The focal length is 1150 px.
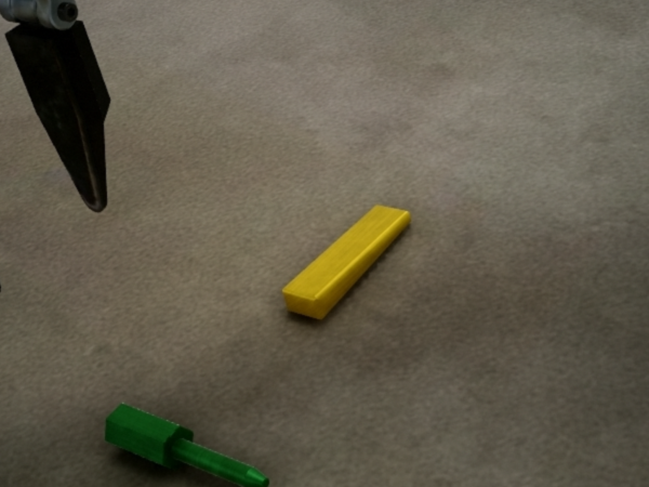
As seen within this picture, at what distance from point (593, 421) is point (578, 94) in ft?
0.662

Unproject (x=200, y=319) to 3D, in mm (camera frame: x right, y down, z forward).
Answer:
(-48, 30, 445)

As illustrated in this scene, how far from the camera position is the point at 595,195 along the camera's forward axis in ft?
1.480

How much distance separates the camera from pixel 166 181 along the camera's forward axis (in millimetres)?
537

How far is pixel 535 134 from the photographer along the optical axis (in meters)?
0.496

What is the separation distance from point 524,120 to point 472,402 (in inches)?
6.85

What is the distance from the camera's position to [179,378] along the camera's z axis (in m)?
0.420

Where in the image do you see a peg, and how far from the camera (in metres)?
(170, 449), 0.376 metres

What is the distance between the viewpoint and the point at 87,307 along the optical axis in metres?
0.469

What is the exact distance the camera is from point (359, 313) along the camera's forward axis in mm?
426

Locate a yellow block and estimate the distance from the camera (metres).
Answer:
[312,281], 0.429 metres

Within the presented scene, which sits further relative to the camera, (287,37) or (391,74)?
(287,37)

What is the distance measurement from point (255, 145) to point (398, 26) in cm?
12.1

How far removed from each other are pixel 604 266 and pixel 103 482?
7.56 inches

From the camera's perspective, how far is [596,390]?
1.204 feet

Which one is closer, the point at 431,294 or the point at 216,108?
the point at 431,294

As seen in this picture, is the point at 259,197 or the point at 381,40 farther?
the point at 381,40

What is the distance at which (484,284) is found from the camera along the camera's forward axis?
0.423 metres

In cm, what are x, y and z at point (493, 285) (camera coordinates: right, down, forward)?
(6.2, 1.5, 42.1)
